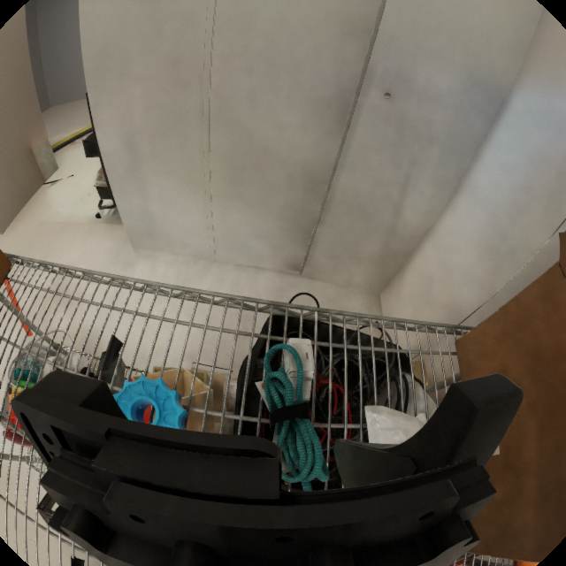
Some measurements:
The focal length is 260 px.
- Could you tell me the side and height adjustment to line the gripper up with the point at (x=294, y=452)? Use centimeters.
- right 1.6 centimetres, then down 8.0 centimetres
- Estimate the camera's range to the teal cable seen at (x=295, y=381). Use centimeters.
- 24.8 centimetres
- Compared with the jaws, is the point at (x=245, y=432) on the left or the right?
- left
- Where does the teal cable seen at (x=295, y=381) sit, left or right, with respect to the gripper?
- right
- Find: distance between gripper tips and the point at (x=405, y=409). Use centimeters.
- 27.2 centimetres
- How far forward of the tool tip is the point at (x=245, y=432), along the tool axis? Use centimeters.
- 24.0 centimetres
